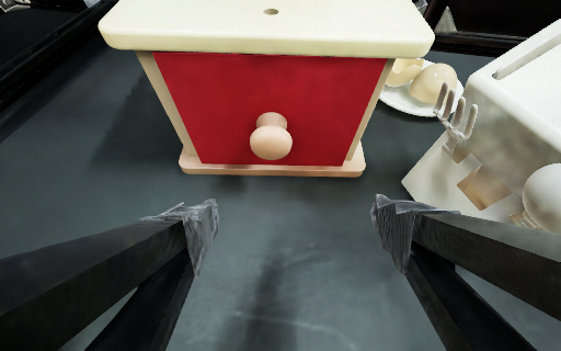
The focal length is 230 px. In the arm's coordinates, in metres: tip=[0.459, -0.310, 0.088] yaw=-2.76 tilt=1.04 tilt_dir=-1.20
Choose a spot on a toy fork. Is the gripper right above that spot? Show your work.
Toy fork: at (449, 142)
Spot straight below the gripper: (287, 249)
Gap right in the picture ≈ 0.091 m
Gap up in the picture ≈ 0.044 m
Picture right, in the arm's axes = (cos(yaw), sin(yaw)) = (cos(-2.76), sin(-2.76)) = (-0.928, -0.372)
Picture up, in the arm's axes = (-sin(yaw), cos(yaw)) = (0.372, -0.928)
Move = gap right · picture right + gap up · picture up = 0.091 · (-0.928, -0.372) + 0.044 · (0.372, -0.928) = (-0.068, -0.075) m
Target = tip + move = (0.459, -0.310) + (-0.068, -0.075) = (0.391, -0.385) m
Length of the move = √((-0.068)² + (-0.075)²) = 0.101 m
Lined up (within 0.02 m)? 0.101 ≥ 0.02, so no
